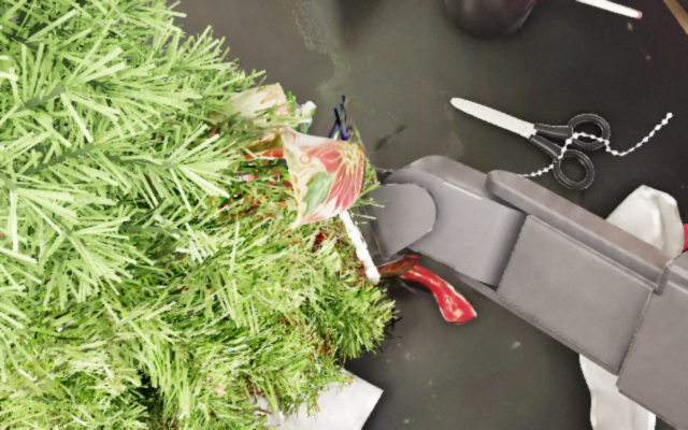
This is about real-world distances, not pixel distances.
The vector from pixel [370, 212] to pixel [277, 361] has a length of 17.4 centimeters.
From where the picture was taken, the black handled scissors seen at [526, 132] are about 90.0 centimeters away.
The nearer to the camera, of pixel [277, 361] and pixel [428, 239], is pixel [277, 361].
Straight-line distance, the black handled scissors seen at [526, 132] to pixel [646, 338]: 28.8 centimeters.
